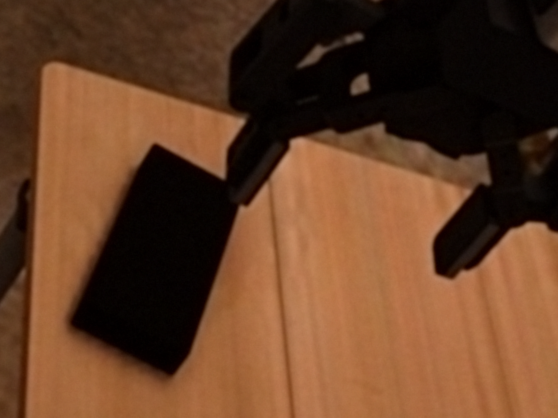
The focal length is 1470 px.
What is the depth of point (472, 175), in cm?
183.7
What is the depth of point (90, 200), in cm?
83.0
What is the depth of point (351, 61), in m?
0.539
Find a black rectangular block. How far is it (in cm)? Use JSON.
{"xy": [197, 215], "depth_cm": 83.3}
